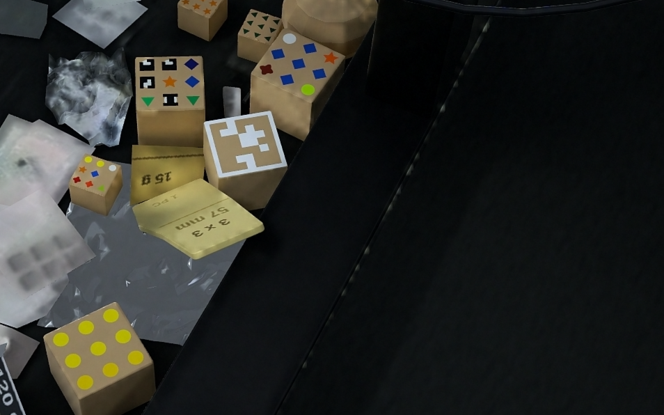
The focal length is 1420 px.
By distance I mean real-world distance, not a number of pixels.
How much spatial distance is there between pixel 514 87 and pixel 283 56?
208 millimetres

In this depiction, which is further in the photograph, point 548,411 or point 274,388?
point 548,411

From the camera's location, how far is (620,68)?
122.3 centimetres

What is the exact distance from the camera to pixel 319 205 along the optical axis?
1.025 meters

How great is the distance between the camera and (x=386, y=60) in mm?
1038

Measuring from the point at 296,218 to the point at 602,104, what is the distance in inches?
12.90

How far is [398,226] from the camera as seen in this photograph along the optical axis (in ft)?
3.668

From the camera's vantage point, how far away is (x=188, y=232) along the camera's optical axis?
1.007 metres

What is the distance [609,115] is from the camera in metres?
1.194

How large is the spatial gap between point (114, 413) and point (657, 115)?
522 mm

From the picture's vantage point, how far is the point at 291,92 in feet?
3.646

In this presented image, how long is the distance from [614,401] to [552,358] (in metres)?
0.055

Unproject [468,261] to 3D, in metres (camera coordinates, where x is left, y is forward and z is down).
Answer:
(-0.106, 1.106, 0.042)

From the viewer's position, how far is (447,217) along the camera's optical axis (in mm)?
1126

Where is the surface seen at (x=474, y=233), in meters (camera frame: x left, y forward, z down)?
(-0.113, 1.120, 0.021)

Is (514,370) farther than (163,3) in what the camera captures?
No

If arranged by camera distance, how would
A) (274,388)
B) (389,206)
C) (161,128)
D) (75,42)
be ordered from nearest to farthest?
(274,388) < (389,206) < (161,128) < (75,42)
